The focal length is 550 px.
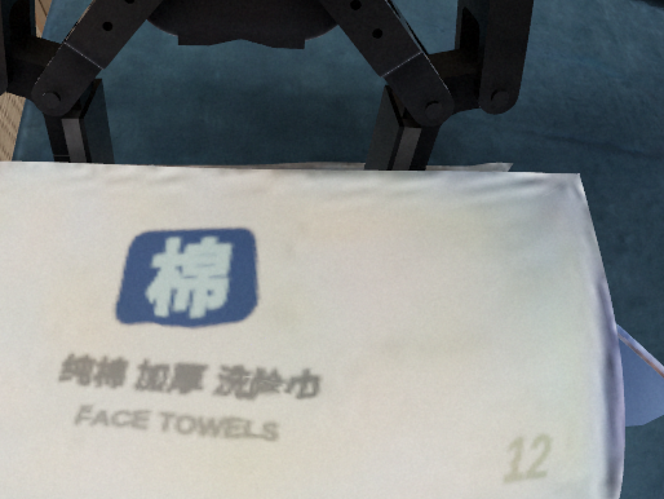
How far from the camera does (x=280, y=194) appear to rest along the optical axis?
136 mm

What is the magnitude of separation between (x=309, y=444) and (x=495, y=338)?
5.0 cm

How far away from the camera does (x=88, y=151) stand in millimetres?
141

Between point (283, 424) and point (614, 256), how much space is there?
28.2 centimetres

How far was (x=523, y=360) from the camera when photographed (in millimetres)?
127

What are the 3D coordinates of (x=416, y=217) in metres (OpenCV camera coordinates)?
(0.021, -0.008, 0.137)

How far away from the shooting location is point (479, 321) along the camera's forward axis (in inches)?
5.08

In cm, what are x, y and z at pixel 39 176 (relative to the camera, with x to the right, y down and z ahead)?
(-8.0, -1.9, 13.3)

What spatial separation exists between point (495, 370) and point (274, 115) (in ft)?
0.75

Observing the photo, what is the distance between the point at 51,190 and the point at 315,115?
0.21m

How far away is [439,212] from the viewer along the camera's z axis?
0.453 ft

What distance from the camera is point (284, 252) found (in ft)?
0.43

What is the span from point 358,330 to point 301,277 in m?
0.02

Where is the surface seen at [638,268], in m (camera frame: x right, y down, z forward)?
(0.203, 0.016, 0.322)

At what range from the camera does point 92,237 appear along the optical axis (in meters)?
0.13

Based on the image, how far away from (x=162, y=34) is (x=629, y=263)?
0.34m

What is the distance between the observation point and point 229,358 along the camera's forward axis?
12.2cm

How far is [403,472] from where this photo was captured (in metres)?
0.12
